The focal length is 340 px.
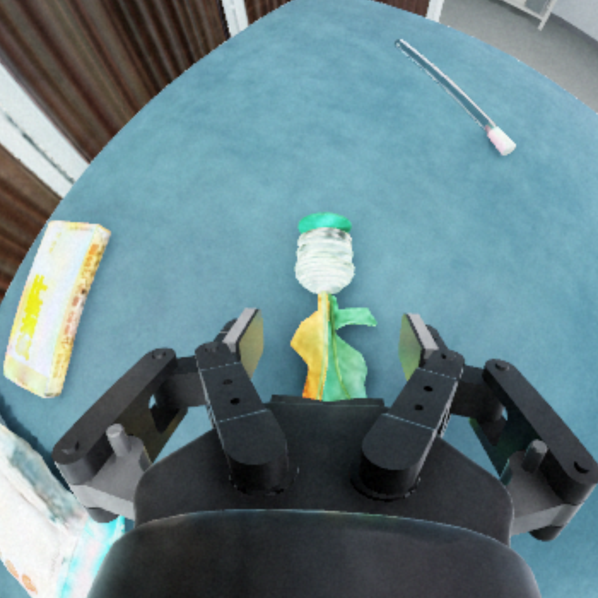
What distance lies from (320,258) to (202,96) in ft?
0.842

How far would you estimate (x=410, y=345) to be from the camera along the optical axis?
129mm

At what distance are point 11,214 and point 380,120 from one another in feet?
1.392

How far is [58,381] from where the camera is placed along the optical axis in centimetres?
22.7

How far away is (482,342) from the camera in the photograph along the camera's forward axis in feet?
0.725

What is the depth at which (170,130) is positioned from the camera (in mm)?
305

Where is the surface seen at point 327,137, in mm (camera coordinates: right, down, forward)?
(23, -147, 285)

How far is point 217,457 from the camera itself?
67 millimetres

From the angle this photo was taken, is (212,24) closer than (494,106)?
No

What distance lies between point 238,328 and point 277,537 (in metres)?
0.109

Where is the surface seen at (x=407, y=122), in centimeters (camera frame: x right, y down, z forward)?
(9.9, -17.4, 28.7)

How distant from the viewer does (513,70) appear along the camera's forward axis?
320 millimetres

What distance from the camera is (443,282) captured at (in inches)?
9.31

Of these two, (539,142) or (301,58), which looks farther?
(301,58)

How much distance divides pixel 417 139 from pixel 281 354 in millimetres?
228

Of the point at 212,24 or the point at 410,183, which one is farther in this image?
the point at 212,24

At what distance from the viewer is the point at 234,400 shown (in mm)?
79
